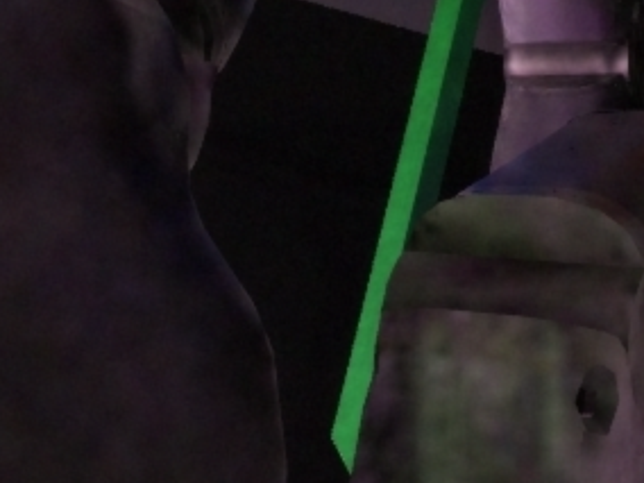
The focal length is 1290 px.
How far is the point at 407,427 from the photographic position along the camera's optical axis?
7.1cm

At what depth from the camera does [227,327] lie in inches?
2.43

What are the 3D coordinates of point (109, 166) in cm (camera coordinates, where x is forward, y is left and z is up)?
(6.5, 1.1, 0.4)

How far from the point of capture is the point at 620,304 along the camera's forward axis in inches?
2.81

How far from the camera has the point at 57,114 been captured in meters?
0.07

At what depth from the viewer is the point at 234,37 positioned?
8.9 centimetres

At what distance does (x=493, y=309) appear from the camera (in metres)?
0.07

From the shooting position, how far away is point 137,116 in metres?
0.07

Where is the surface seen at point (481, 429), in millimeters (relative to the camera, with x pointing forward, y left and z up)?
(69, -8, -10)

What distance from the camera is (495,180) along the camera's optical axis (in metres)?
0.08

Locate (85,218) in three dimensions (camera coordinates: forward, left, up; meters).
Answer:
(0.061, 0.011, 0.001)

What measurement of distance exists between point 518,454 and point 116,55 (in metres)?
0.03

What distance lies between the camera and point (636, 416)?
0.07 metres

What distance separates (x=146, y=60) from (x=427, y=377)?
2.4 centimetres

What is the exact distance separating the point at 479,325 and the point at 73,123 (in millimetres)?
24
